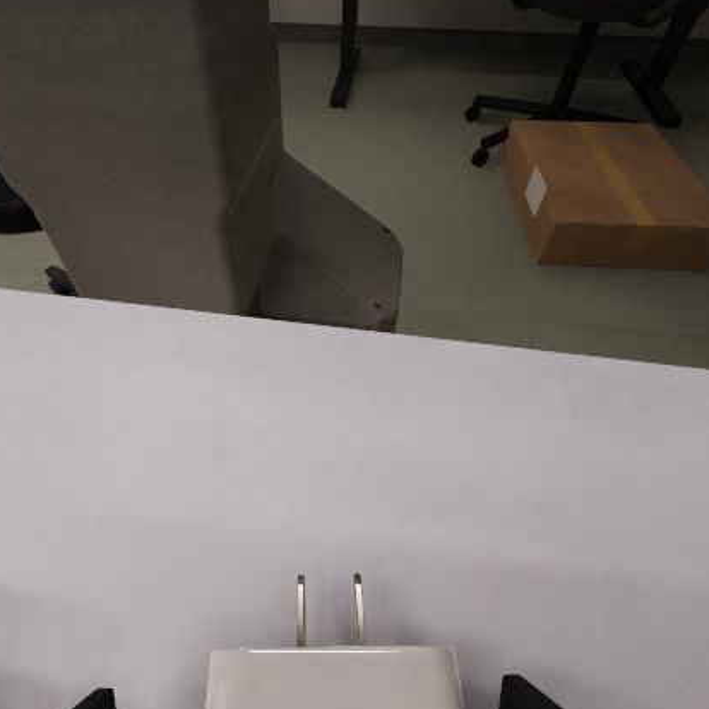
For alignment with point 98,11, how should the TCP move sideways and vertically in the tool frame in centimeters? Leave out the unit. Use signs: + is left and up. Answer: (+11.5, +22.5)
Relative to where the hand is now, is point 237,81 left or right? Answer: left
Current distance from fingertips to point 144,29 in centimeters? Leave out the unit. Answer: 32.2
